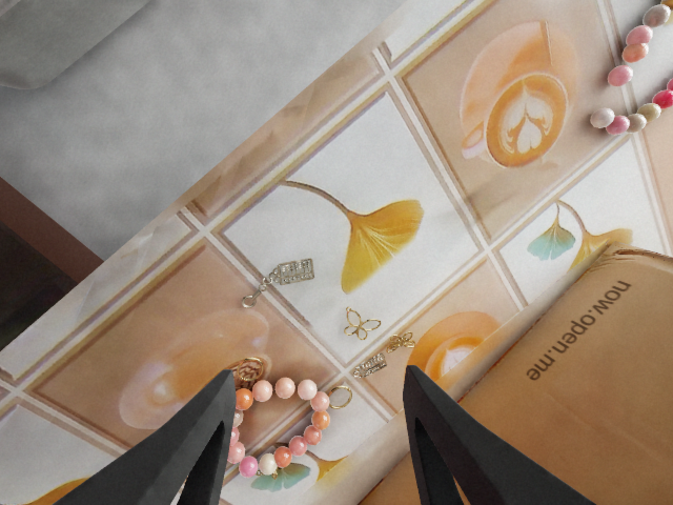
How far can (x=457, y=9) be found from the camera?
0.152m

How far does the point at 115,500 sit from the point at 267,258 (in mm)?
108

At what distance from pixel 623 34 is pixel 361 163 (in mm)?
141

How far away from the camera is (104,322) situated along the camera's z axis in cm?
14.7

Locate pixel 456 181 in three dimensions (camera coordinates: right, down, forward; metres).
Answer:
(0.058, -0.034, 0.179)

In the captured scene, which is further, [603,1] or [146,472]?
[603,1]

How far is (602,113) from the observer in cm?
18.3

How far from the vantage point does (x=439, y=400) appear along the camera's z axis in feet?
0.296

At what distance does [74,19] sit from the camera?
1.201 ft

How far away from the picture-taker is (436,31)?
15.2cm

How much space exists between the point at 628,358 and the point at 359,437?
0.464 ft

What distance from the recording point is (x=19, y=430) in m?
0.149

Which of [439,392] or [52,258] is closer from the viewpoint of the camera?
[439,392]

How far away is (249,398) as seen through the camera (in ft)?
0.559

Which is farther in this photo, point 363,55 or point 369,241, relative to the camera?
point 369,241

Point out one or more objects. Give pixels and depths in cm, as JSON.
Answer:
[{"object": "pink bead bracelet", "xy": [318, 417], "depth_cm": 18.8}]

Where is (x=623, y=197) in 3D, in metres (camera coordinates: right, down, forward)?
(0.163, -0.031, 0.216)

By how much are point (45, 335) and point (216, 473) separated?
0.098 metres
